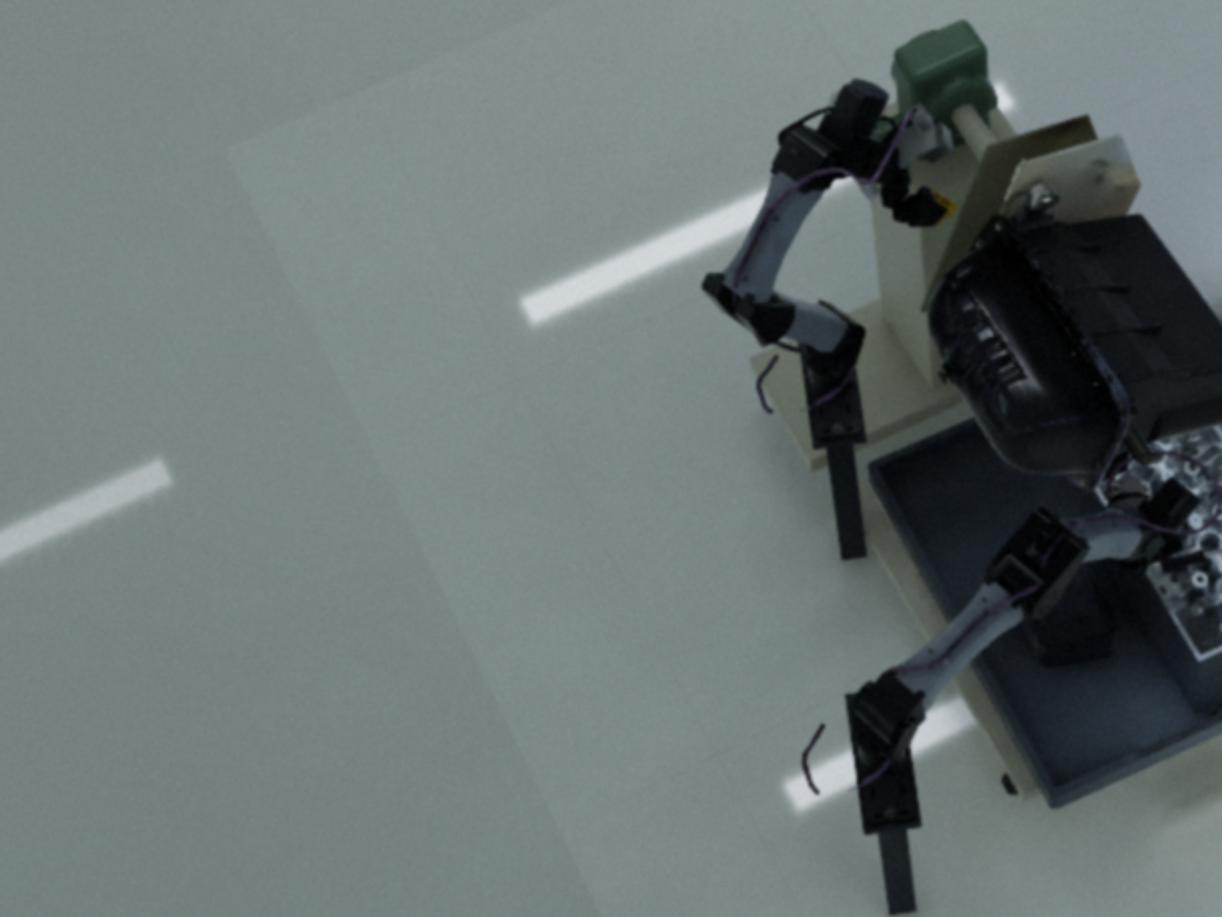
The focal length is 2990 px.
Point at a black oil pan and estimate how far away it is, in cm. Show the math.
Location: (982, 348)
Edges: (951, 267), (1101, 481)
Span in the image = sqrt((1101 - 951)^2 + (481 - 267)^2) = 261 px
Real span: about 35.4 cm
Distance = focal length * real span / span in the image = 2990 * 35.4 / 261 = 405.5 cm
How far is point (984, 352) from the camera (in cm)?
399.4
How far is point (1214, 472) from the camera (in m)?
4.648
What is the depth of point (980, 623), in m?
4.058
